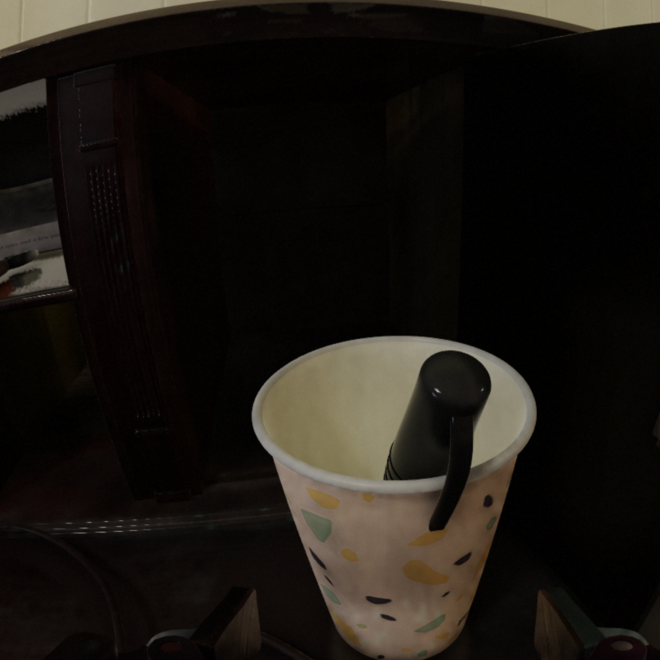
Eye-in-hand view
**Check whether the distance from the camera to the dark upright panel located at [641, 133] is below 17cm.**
yes

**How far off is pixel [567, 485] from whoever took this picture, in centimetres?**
roughly 16.9cm

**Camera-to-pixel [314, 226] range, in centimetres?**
roughly 45.5cm

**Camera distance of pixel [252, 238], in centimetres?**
roughly 45.2cm

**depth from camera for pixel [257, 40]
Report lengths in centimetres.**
roughly 17.7cm

